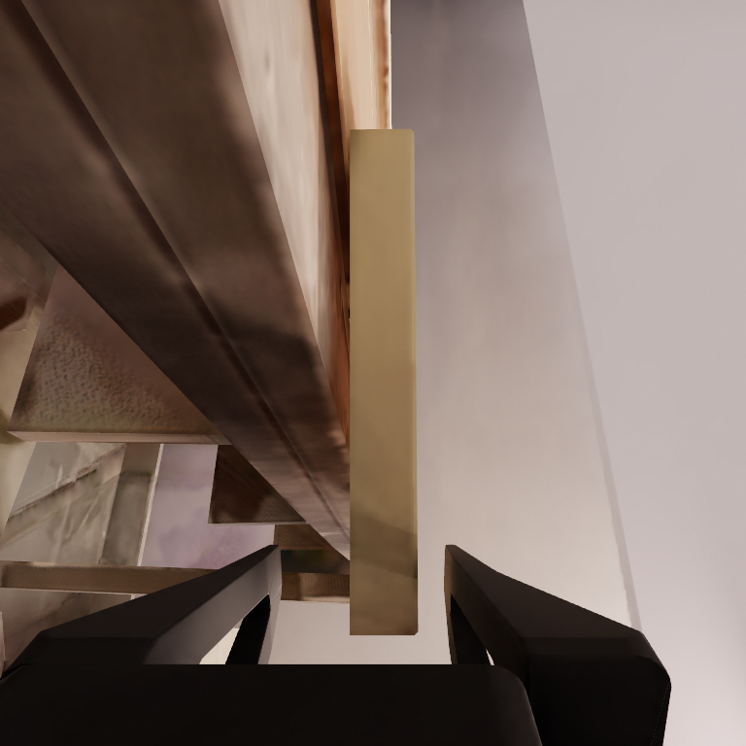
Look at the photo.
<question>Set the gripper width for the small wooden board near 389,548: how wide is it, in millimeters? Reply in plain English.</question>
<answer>Width-wise, the small wooden board near 389,548 comes in at 17 mm.</answer>
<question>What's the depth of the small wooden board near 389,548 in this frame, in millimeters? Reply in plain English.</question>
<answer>In this image, the depth of the small wooden board near 389,548 is roughly 144 mm.</answer>
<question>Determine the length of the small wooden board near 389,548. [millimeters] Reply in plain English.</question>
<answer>The span of the small wooden board near 389,548 along its longest direction is 134 mm.</answer>
